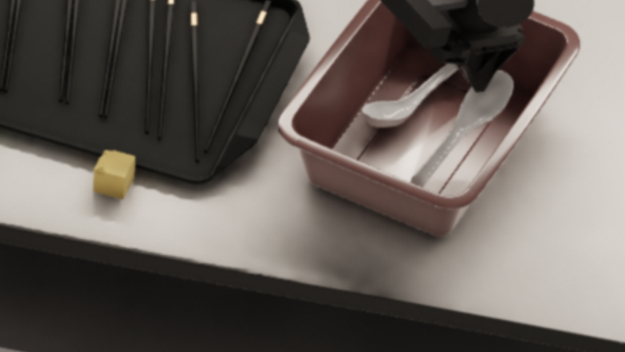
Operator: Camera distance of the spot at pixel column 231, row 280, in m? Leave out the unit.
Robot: 4.15
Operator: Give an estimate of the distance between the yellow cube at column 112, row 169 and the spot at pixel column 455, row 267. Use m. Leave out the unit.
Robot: 0.37
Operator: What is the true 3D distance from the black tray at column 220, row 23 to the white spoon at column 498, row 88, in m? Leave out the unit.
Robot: 0.34
